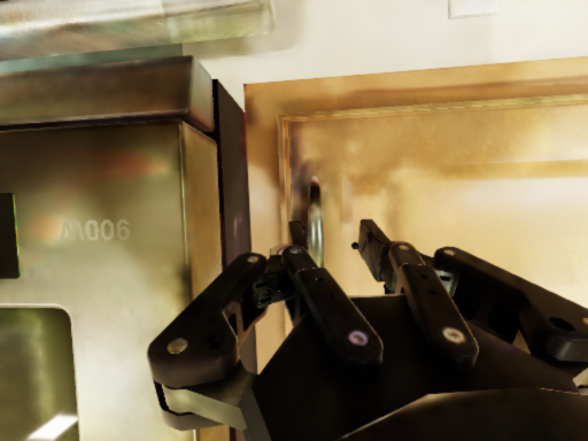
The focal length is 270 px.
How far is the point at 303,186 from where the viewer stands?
19.5 centimetres

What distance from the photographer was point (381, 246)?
13.3cm

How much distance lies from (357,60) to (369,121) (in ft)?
1.300

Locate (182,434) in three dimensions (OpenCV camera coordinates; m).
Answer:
(-0.056, 0.108, 0.136)

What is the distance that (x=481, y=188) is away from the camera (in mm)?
186

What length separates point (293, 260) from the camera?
0.374 feet

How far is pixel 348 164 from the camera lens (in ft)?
0.626

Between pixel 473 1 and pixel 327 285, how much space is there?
633 millimetres

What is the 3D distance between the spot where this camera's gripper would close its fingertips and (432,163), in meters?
0.087

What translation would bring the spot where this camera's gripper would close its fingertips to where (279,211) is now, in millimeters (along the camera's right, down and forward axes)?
(-35, -15, 52)

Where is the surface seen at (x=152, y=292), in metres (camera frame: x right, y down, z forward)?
(-0.070, 0.035, 0.133)

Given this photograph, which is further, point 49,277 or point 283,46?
point 283,46

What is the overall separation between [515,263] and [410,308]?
15.1 cm

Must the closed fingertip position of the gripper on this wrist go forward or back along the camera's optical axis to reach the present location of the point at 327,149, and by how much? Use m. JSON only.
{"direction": "forward", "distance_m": 0.022}

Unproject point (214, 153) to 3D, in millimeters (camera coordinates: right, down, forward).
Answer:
(-49, -41, 166)

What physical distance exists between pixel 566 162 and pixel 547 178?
0.014 m

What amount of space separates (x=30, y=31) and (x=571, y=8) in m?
0.894

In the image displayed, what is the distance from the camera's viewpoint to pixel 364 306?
0.297 feet

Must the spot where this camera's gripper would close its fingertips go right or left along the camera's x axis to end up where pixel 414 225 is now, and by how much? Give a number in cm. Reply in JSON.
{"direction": "right", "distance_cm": 6.2}

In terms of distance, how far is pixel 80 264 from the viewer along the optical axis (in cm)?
13.6

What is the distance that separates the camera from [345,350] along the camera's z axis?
2.60 inches

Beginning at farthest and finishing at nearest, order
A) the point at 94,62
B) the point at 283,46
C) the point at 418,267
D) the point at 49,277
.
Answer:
1. the point at 94,62
2. the point at 283,46
3. the point at 49,277
4. the point at 418,267

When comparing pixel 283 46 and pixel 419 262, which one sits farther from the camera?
pixel 283 46

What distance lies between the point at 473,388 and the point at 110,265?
0.499 feet

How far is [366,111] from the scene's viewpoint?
19.5 cm

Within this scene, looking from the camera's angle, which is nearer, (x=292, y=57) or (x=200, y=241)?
(x=200, y=241)

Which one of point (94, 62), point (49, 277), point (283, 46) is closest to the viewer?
point (49, 277)
